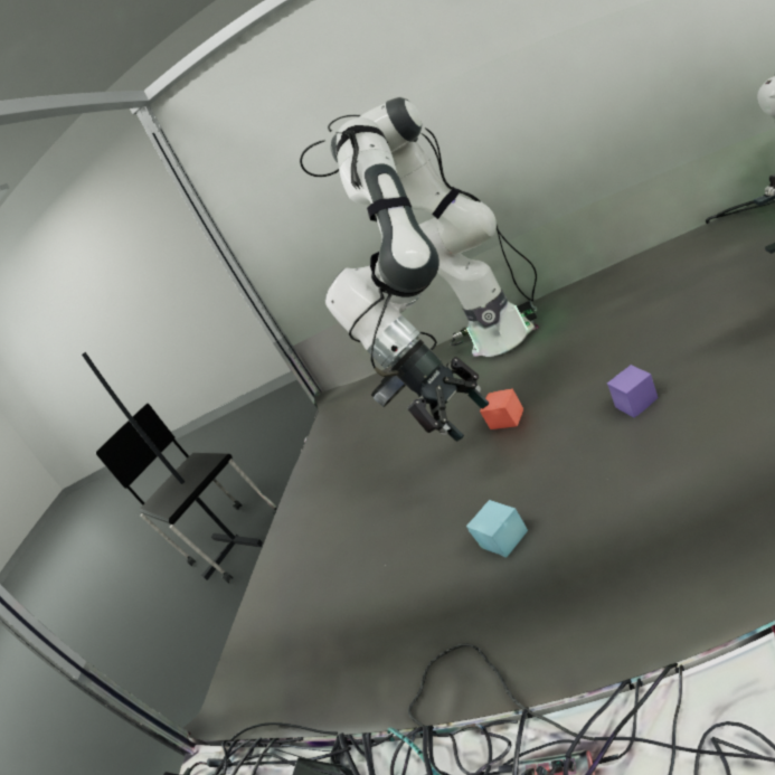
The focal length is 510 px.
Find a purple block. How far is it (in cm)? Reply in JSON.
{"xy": [626, 388], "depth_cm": 87.2}
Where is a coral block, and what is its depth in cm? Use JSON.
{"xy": [506, 406], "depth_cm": 102.6}
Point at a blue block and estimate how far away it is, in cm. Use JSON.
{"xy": [503, 528], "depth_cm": 74.7}
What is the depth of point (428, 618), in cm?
71.5
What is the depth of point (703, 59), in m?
1.20
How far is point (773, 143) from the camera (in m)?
1.30
